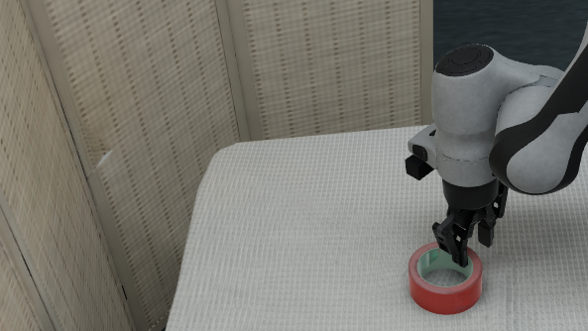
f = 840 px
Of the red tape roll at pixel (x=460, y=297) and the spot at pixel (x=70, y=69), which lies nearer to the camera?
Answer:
the red tape roll at pixel (x=460, y=297)
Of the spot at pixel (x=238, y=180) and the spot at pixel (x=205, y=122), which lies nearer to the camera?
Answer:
the spot at pixel (x=238, y=180)
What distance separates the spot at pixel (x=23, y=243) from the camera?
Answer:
1.22 meters
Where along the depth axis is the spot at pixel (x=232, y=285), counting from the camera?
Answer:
1.29 meters
